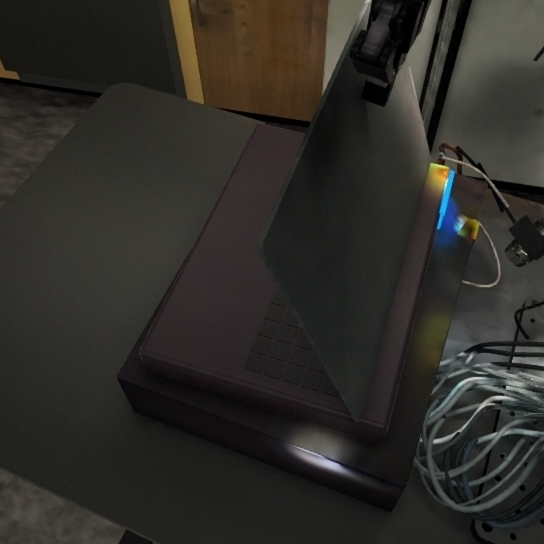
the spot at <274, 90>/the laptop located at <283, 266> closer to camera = The laptop located at <283, 266>
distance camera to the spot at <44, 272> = 809 mm
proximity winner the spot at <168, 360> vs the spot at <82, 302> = The spot at <168, 360>
